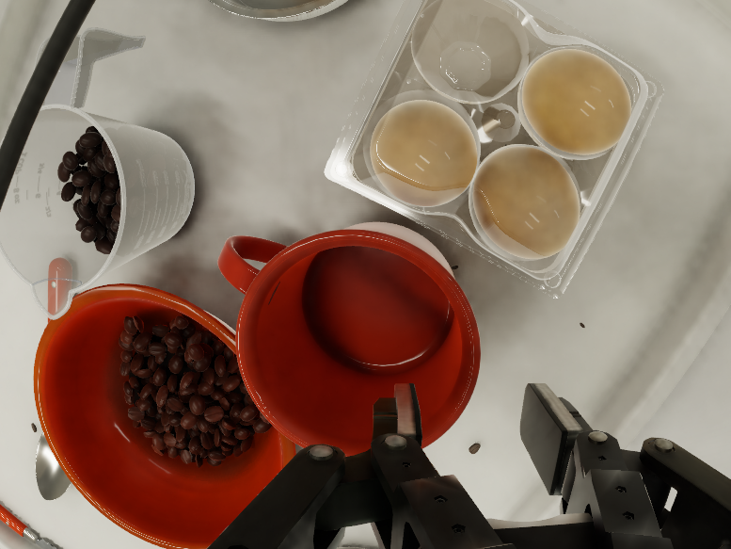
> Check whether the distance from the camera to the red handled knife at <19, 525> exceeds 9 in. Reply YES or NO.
YES
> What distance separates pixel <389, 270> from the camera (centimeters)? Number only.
24.7
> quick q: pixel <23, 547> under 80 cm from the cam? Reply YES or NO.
YES
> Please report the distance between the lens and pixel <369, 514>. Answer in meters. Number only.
0.113
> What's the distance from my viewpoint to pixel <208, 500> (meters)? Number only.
0.267
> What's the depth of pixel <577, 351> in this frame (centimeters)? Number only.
24.3
